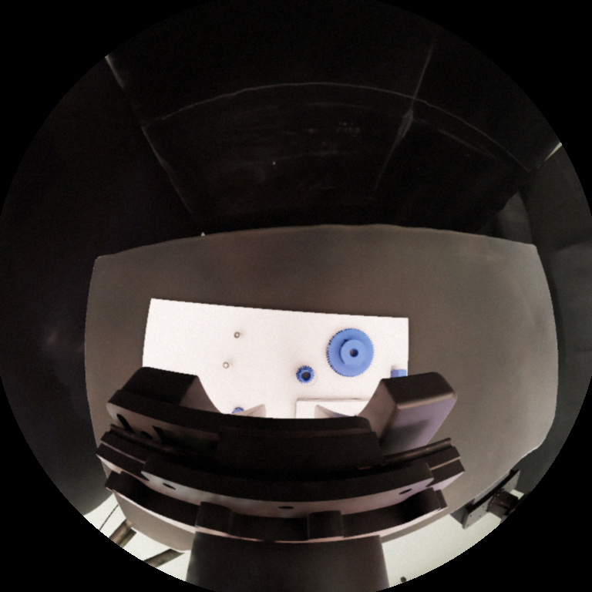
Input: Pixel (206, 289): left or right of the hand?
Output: left
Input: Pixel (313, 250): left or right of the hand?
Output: right
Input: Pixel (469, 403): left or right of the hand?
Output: right
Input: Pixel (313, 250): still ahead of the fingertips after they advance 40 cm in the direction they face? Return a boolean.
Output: false
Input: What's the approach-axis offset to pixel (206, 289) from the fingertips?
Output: 0.166 m
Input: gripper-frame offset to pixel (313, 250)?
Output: right by 0.031 m, then up by 0.086 m, then forward by 0.201 m
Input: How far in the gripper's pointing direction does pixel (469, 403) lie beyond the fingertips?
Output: 0.058 m
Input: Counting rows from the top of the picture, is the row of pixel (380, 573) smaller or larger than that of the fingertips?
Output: larger
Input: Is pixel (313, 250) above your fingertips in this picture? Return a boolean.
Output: true
